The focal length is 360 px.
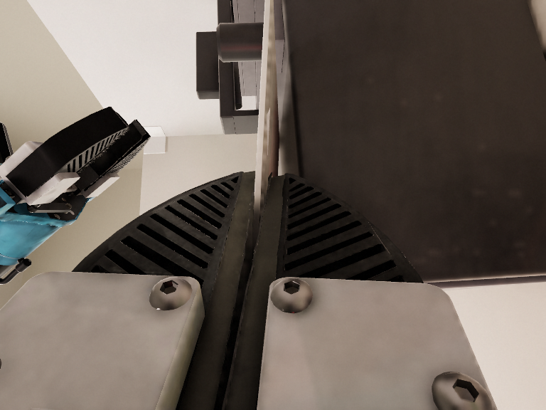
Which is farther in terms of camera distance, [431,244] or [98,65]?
[98,65]

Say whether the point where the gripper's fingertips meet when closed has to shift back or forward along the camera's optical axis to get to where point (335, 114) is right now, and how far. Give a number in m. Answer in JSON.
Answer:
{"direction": "forward", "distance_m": 0.040}

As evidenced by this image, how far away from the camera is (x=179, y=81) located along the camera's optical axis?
66.0 centimetres

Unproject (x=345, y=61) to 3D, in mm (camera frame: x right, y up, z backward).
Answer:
(35, 69, -173)

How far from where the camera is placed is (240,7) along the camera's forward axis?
215mm

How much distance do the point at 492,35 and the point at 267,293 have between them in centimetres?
18.6

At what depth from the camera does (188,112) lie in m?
0.754

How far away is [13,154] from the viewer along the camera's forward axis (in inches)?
10.43

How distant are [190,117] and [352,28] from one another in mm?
639

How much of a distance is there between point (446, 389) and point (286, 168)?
0.174 metres

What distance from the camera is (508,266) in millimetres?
149

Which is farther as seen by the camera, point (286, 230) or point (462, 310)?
point (462, 310)

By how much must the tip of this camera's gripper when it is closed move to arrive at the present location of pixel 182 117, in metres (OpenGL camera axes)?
(-0.192, 0.185, -0.644)

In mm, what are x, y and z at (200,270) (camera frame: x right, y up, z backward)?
(-16, -14, -79)

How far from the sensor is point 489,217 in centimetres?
15.4

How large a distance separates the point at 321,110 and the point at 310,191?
0.231 ft

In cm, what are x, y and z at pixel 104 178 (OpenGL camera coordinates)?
(-17.3, 2.7, -36.8)

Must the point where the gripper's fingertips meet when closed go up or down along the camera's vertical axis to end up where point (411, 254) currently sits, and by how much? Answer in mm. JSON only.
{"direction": "down", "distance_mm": 22}

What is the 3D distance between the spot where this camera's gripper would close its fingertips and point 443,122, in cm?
9.8

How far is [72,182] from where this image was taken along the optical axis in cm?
29.5

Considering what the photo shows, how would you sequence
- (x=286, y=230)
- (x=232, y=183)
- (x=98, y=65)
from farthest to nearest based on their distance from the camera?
(x=98, y=65), (x=232, y=183), (x=286, y=230)

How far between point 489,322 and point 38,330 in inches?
10.29

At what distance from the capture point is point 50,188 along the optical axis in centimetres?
26.9

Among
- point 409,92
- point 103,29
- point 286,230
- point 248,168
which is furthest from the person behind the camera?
point 248,168

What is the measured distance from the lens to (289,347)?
0.173 ft

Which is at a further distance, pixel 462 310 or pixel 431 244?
pixel 462 310

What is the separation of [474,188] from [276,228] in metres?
0.110
